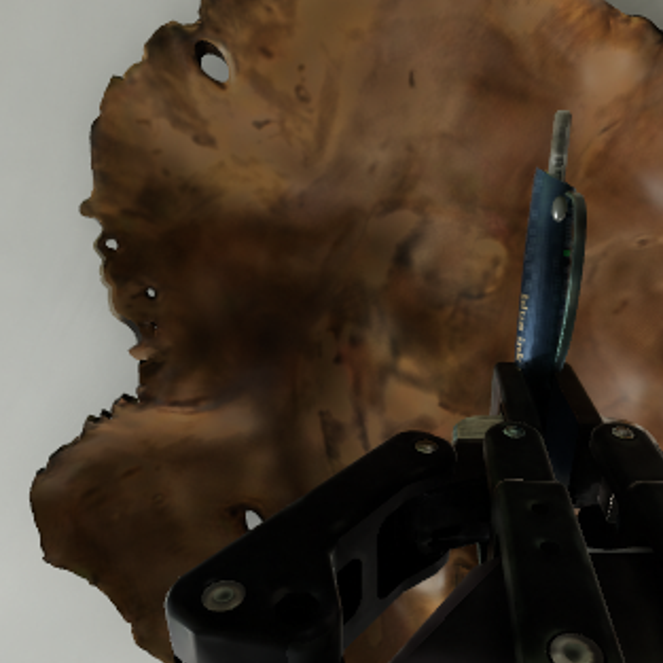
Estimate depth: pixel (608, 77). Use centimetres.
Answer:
19.0
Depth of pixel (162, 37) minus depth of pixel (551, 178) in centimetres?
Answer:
5.3
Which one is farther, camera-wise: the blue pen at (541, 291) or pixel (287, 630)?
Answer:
blue pen at (541, 291)
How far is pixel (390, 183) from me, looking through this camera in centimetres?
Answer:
23.1
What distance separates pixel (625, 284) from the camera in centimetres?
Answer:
22.8
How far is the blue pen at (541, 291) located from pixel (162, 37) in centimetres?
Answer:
12.9
